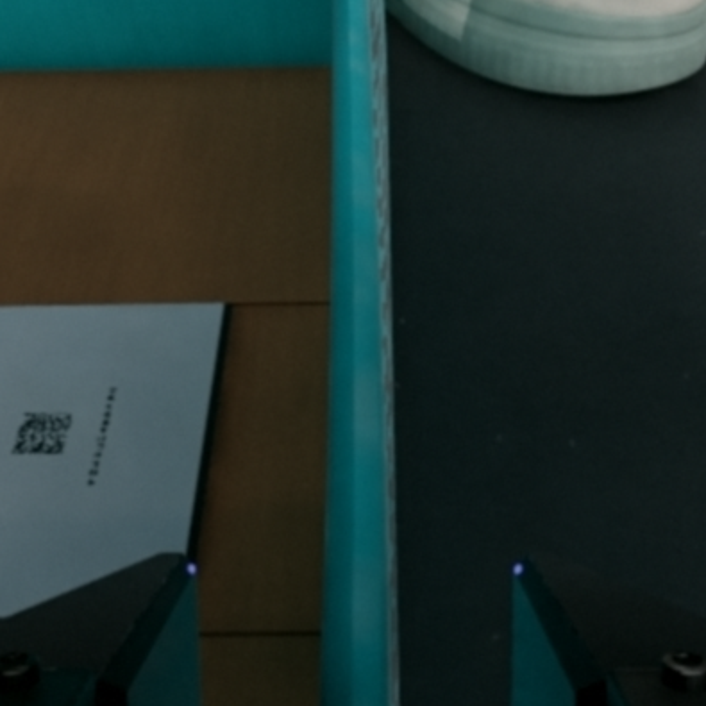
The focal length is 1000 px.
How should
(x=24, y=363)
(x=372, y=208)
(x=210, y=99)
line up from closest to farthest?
(x=372, y=208) → (x=24, y=363) → (x=210, y=99)

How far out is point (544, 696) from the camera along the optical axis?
9.2 centimetres

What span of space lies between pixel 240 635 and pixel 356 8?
6.16 inches

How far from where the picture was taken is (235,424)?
29.7 cm

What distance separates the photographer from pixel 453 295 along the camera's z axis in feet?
1.096

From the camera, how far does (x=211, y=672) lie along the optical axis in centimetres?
24.6

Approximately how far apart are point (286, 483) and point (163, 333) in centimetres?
6.9

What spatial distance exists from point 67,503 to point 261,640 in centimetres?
6.9

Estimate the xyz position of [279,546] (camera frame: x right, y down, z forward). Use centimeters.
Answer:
(-2.0, 5.2, 27.0)

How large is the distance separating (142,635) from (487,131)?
333 mm

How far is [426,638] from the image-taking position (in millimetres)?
254

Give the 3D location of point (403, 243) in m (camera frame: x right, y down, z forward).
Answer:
(0.018, -0.038, 0.352)

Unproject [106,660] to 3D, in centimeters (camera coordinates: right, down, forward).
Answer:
(-2.0, 2.4, 8.1)

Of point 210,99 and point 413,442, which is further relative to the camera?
point 210,99

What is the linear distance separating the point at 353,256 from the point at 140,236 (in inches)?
9.45

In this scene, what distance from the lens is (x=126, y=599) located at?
96 mm

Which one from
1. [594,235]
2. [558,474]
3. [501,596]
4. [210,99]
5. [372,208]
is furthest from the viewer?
[210,99]

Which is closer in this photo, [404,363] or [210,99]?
[404,363]

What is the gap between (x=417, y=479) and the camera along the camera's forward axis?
11.26 inches

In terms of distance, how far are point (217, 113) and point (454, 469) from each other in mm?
190

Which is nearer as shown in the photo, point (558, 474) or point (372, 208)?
point (372, 208)

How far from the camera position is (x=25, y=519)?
0.274m

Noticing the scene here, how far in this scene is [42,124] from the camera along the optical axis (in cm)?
39.8
